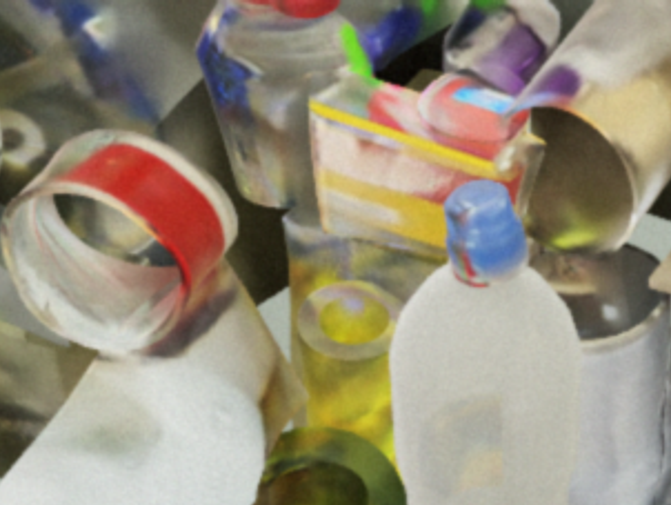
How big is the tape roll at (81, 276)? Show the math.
Actual span ≈ 9.5 cm
Edges: (48, 326), (173, 148)
Apparent span = √((173 − 48)² + (326 − 148)²) = 218 px
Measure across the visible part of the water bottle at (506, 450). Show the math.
Actual span ≈ 7.6 cm
Edges: (395, 450), (577, 450)
Apparent span = 577 − 395 = 182 px
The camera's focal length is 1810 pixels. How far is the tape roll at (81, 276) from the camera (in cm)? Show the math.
Distance from the camera = focal length × actual span ÷ apparent span = 1810 × 9.5 ÷ 218 = 78.9 cm
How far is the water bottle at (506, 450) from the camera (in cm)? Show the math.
Distance from the camera = focal length × actual span ÷ apparent span = 1810 × 7.6 ÷ 182 = 75.6 cm
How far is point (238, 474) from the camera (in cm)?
78.4
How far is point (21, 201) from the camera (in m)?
0.764
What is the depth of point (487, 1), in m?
0.811
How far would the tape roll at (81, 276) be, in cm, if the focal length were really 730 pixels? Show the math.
Distance from the camera = focal length × actual span ÷ apparent span = 730 × 9.5 ÷ 218 = 31.8 cm
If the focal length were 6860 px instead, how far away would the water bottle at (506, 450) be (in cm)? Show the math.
Distance from the camera = focal length × actual span ÷ apparent span = 6860 × 7.6 ÷ 182 = 286.5 cm
